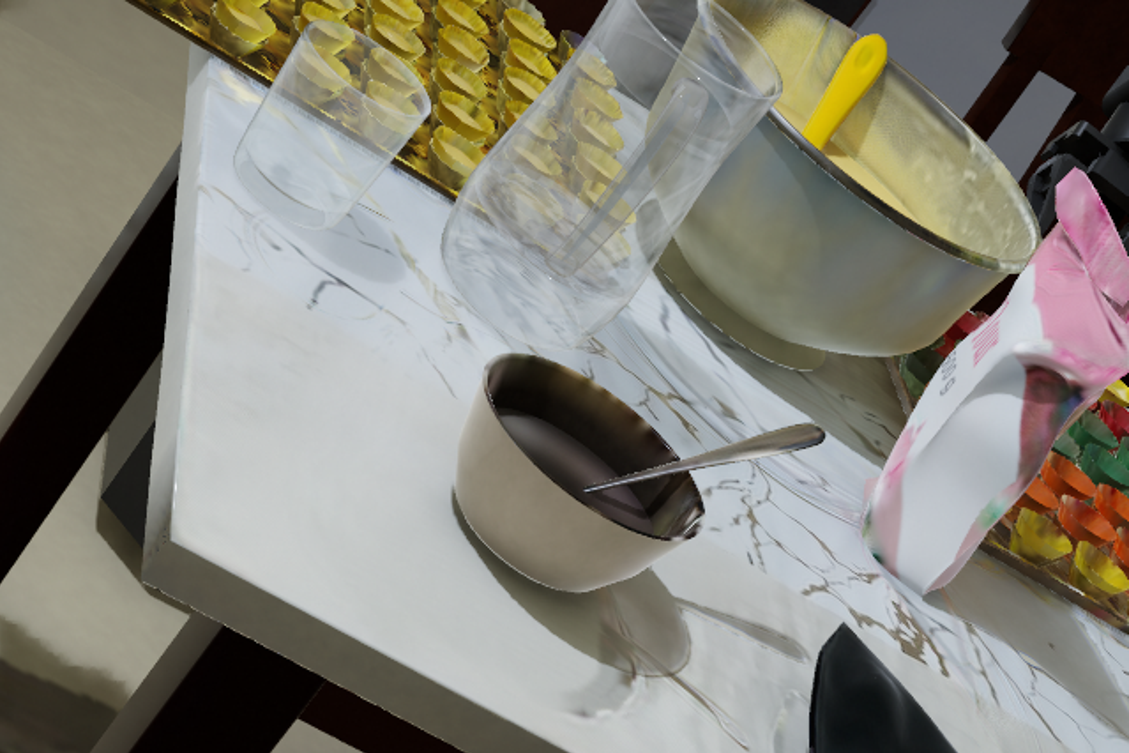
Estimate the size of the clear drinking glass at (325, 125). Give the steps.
Real size ~ 11.5 cm
Opposite edges: (265, 206), (384, 47)
Size in the image = sqrt((384 - 265)**2 + (206 - 47)**2) = 199 px
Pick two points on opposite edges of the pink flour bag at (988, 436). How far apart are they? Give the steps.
Real size ~ 23.3 cm
Opposite edges: (897, 577), (1119, 236)
Size in the image = sqrt((1119 - 897)**2 + (577 - 236)**2) = 407 px
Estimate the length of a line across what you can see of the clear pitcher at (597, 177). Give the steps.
Real size ~ 22.6 cm
Opposite edges: (486, 318), (729, 12)
Size in the image = sqrt((729 - 486)**2 + (318 - 12)**2) = 391 px
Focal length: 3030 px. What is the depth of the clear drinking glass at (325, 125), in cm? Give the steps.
Depth = focal length * real size / size in the image = 3030 * 11.5 / 199 = 175.1 cm
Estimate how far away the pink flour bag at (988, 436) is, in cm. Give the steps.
Depth = focal length * real size / size in the image = 3030 * 23.3 / 407 = 173.5 cm
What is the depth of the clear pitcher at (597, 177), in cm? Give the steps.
Depth = focal length * real size / size in the image = 3030 * 22.6 / 391 = 175.1 cm
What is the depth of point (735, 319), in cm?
192.7
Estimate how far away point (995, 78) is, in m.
2.59
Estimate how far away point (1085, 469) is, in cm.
207.5
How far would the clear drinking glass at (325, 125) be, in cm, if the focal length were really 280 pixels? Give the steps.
Depth = focal length * real size / size in the image = 280 * 11.5 / 199 = 16.2 cm
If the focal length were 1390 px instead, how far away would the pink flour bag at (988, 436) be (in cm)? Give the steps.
Depth = focal length * real size / size in the image = 1390 * 23.3 / 407 = 79.6 cm
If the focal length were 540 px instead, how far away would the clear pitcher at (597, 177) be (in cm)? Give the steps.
Depth = focal length * real size / size in the image = 540 * 22.6 / 391 = 31.2 cm
